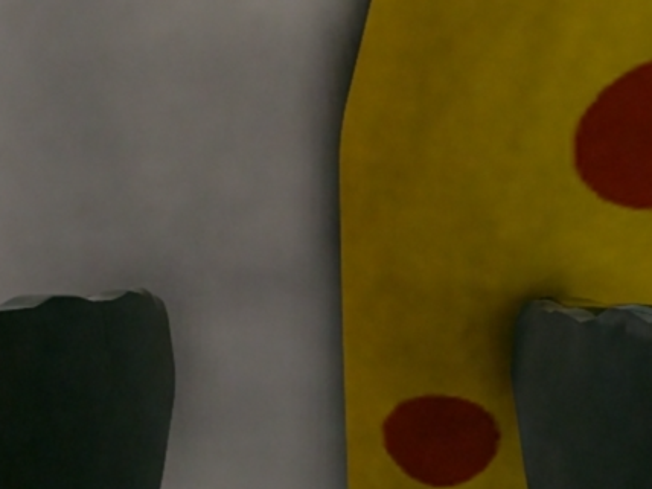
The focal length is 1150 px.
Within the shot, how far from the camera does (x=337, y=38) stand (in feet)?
0.350

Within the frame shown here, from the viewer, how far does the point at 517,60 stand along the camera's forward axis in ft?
0.311

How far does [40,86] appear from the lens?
11.4cm

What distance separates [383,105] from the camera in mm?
102

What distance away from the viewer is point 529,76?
0.313ft

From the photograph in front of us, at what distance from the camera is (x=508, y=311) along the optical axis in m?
0.110

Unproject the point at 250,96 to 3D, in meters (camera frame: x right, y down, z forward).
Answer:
(-0.007, -0.014, 0.111)

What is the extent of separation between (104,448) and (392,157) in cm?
3.7

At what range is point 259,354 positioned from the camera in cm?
12.8

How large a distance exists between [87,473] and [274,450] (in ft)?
0.186

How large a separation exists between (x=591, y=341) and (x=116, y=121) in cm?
5.6

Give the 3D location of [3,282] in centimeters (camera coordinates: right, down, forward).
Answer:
(-3.6, 0.4, 12.8)

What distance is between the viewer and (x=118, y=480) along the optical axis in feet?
0.296

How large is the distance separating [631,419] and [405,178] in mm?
38

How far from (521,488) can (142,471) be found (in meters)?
0.044

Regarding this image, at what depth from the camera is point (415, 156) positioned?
0.103 meters

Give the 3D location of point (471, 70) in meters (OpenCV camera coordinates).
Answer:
(0.012, -0.015, 0.096)
